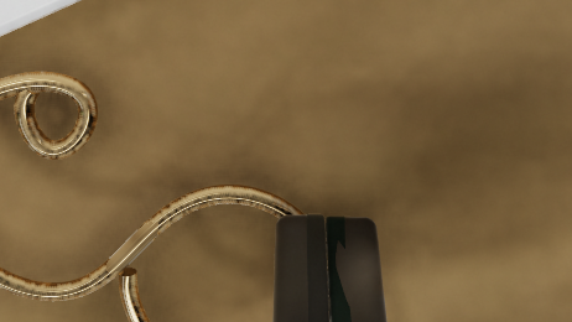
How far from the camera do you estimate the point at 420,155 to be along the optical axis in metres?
0.148

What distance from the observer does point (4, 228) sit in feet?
0.512

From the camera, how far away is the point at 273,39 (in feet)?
0.465

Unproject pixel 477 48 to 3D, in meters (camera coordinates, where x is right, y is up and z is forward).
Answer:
(0.030, 0.018, 0.140)

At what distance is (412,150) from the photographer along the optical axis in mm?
148

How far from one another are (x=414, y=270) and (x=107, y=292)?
0.179 feet

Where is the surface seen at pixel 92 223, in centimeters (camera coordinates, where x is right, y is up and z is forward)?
(-3.4, -1.1, 15.5)

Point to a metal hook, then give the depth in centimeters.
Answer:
(19, 83), 12.8 centimeters

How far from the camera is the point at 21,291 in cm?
14.1

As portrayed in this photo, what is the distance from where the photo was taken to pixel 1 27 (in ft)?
0.137

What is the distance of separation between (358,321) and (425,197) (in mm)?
42

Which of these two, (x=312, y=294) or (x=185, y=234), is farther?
(x=185, y=234)

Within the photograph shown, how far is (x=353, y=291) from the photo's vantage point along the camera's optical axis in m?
0.118

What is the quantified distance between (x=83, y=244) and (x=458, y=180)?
66 mm

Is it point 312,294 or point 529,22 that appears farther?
point 529,22

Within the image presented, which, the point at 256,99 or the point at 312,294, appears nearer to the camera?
the point at 312,294

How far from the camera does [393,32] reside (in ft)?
0.460

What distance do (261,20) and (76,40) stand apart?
30 mm
